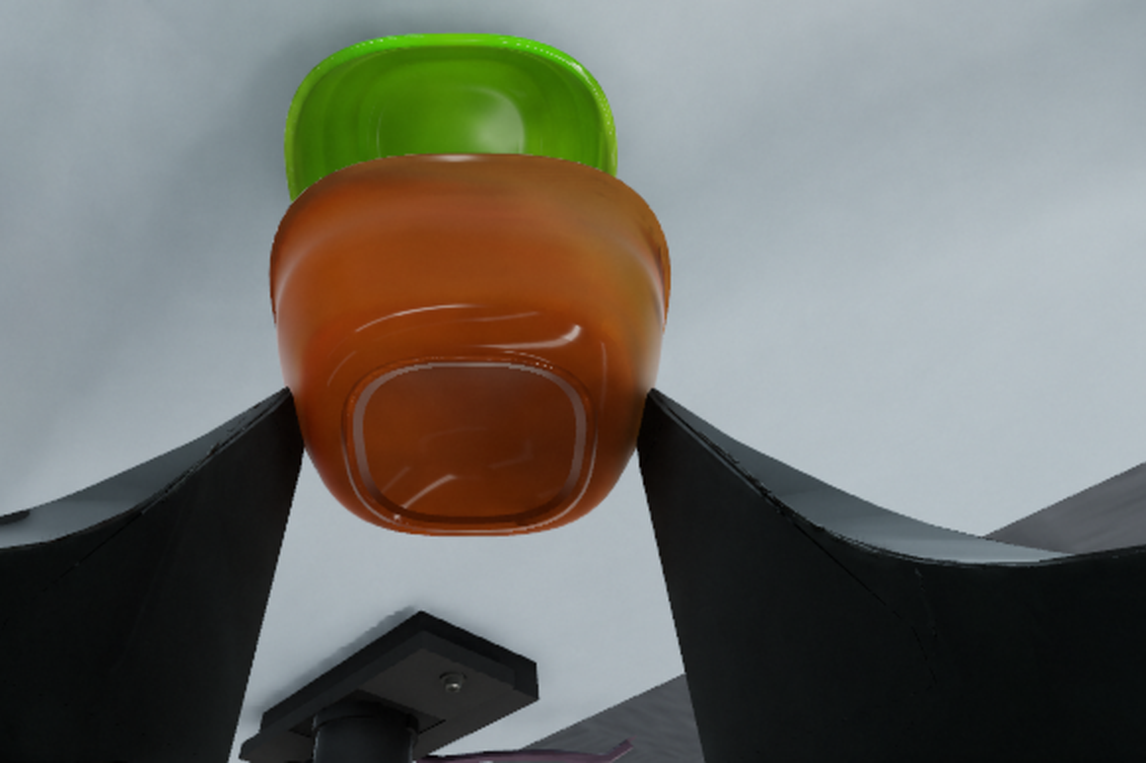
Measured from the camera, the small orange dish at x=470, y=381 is 12.6 cm away.
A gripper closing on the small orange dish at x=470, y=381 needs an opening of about 7.9 cm.
